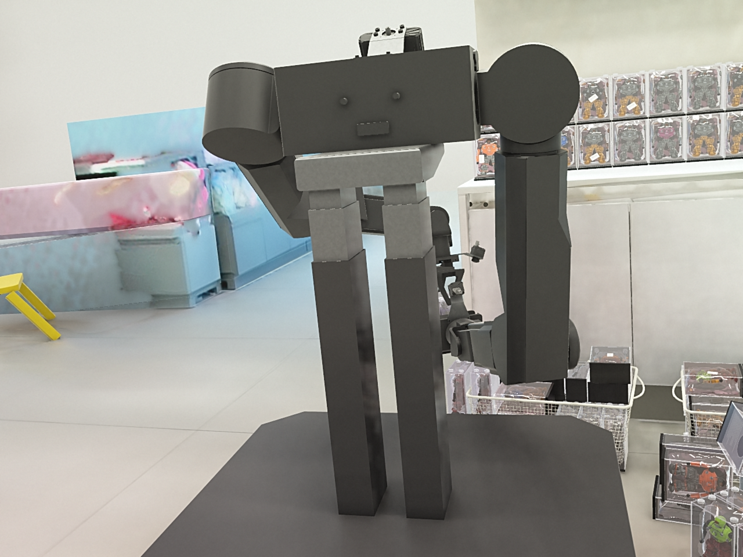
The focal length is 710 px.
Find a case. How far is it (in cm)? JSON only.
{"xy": [624, 143], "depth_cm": 180.8}
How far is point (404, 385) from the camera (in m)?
0.897
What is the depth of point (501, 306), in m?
1.751
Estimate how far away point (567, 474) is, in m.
1.014
